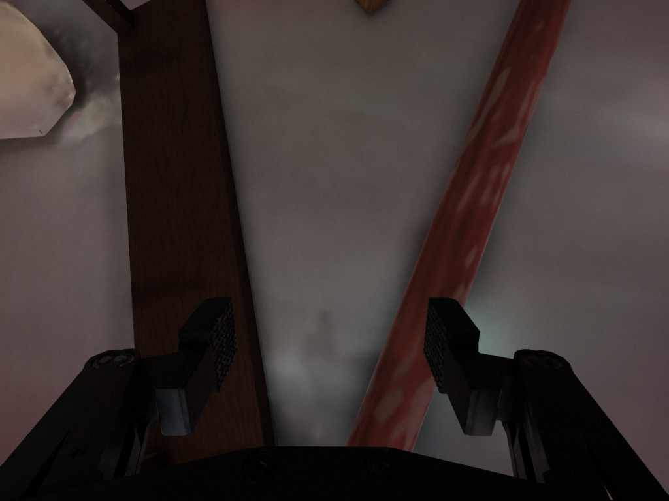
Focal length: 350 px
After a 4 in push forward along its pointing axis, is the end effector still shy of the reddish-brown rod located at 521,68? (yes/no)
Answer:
Yes.
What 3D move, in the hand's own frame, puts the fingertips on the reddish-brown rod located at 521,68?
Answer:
It's 10.8 cm to the right, 8.8 cm up and 13.5 cm forward in the gripper's frame.
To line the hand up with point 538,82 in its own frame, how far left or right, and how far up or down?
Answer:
Aligning the claw with point 538,82 in the end effector's frame takes 11.9 cm to the right and 8.0 cm up.
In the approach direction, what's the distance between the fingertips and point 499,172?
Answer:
I'd say 10.8 cm.
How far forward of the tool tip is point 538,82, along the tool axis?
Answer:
Roughly 13.4 cm.
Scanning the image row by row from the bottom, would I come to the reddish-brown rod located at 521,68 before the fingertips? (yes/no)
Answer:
No.
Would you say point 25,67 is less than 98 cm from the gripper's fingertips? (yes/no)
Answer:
Yes.
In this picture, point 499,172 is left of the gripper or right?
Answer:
Going by the photo, right.
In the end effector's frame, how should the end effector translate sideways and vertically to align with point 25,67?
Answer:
The alignment correction needed for point 25,67 in the gripper's own frame is 29.4 cm to the left and 11.2 cm up.
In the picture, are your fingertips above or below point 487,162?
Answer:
In the picture, the fingertips are below point 487,162.
